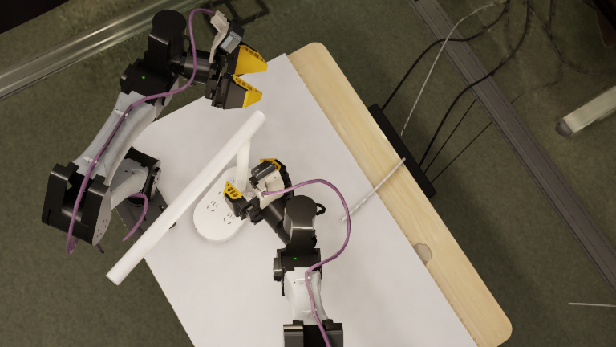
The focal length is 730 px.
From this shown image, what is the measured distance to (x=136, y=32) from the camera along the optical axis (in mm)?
2343

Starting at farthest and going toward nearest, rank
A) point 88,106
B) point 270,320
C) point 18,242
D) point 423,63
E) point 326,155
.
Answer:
point 423,63 → point 88,106 → point 18,242 → point 326,155 → point 270,320

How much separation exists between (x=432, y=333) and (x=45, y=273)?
3.831 ft

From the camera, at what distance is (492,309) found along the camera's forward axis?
157.7 cm

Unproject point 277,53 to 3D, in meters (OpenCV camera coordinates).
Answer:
(-0.100, -0.389, 2.378)

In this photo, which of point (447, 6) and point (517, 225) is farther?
point (447, 6)

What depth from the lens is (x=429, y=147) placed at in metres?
2.325

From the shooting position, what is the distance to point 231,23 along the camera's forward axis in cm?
127.8

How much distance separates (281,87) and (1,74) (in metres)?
1.064

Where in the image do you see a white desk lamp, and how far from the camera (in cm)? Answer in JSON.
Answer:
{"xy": [219, 220], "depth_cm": 152.3}

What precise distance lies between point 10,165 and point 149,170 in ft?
3.204

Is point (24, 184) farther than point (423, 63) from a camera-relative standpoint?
No

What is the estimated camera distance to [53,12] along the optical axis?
2340 mm

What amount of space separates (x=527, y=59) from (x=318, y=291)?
1549 millimetres

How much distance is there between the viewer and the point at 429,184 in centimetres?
226.9

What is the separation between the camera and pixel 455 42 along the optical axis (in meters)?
2.433

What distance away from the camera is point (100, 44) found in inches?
90.69

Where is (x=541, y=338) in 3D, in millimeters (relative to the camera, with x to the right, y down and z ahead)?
(700, 494, 2199)
